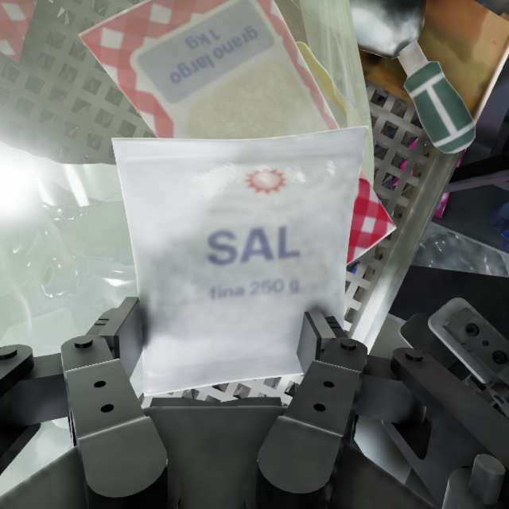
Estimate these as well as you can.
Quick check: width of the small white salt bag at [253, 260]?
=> 8.3 centimetres
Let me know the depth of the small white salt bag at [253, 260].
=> 13.1 centimetres
